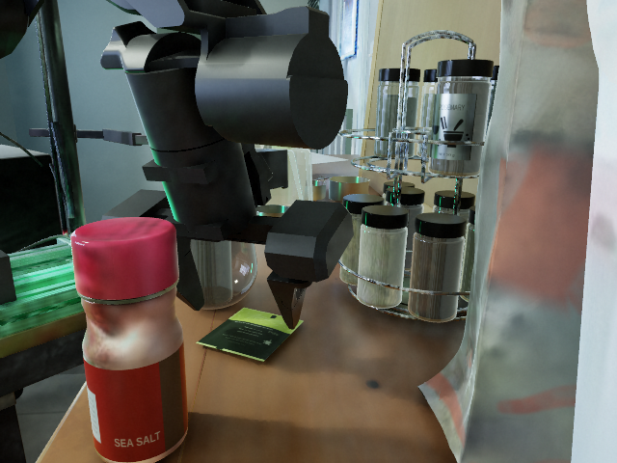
Query: What's the range from the camera to the green packet at column 238, row 334 in centimetres? No need to be exact. Just the number.
Result: 39
Query: How far away does the red lid seasoning bottle at column 149, row 387 sit from the point where this was shot in centimetres? No need to be exact. Just the number.
Result: 25
Query: What's the distance from my viewpoint to the wire spice rack at column 450, row 33 in centimetres? No need to be exact. Just the number.
Result: 40
Query: Estimate how far from the lens the spice jar at column 379, row 243 is. Give it in centimetres. No need to be exact. Just the number.
Result: 41
